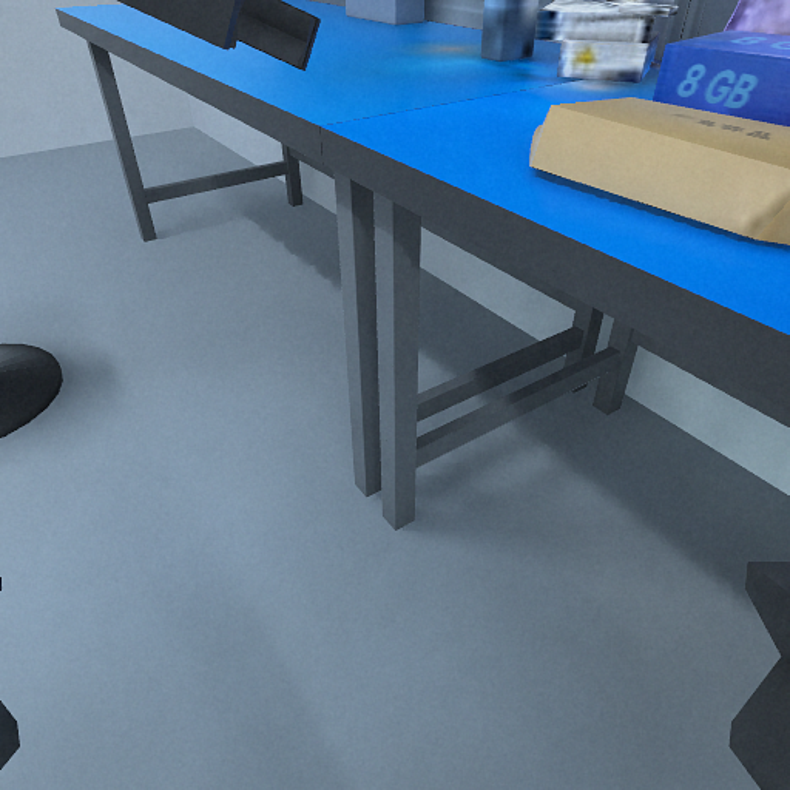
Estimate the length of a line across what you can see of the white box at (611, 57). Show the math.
True span ≈ 16.6 cm
Edges: (560, 57), (653, 57)
Span in pixels = 653 − 560 = 93 px
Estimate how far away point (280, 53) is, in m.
0.277
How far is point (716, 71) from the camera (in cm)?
65.1
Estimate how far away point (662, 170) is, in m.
0.539
